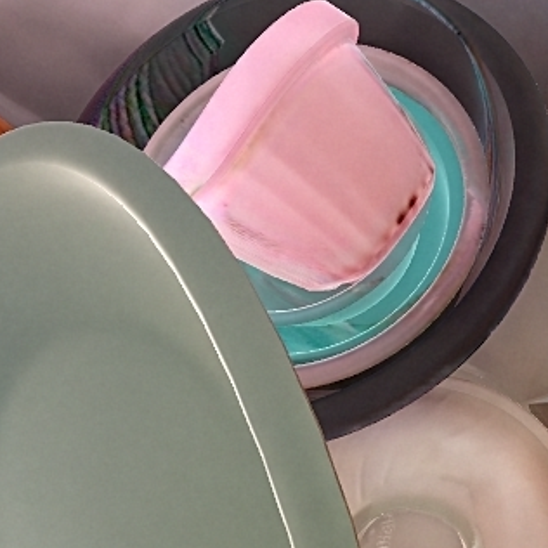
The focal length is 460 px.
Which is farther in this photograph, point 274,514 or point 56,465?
point 56,465

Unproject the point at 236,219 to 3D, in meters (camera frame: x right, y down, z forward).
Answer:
(-0.020, -0.030, 0.251)

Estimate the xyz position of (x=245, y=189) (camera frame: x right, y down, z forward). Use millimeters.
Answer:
(-15, -43, 234)

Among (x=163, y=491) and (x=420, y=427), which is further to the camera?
(x=420, y=427)

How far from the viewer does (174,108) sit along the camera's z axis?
44.7cm

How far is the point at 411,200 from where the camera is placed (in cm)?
23.9

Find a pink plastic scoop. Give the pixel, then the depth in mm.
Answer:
(325, 130), 218 mm

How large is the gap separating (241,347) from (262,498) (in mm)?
73

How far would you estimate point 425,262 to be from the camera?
0.429 m

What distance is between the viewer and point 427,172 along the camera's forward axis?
24.6cm

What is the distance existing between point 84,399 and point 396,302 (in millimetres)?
347

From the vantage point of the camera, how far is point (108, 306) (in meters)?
0.144

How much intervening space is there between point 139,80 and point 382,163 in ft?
0.914

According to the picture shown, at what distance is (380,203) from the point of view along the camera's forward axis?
0.766 ft

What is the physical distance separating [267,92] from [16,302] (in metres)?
0.136

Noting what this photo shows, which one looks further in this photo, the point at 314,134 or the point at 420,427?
the point at 420,427

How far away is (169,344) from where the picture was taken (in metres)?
0.132

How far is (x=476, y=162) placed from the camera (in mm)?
309
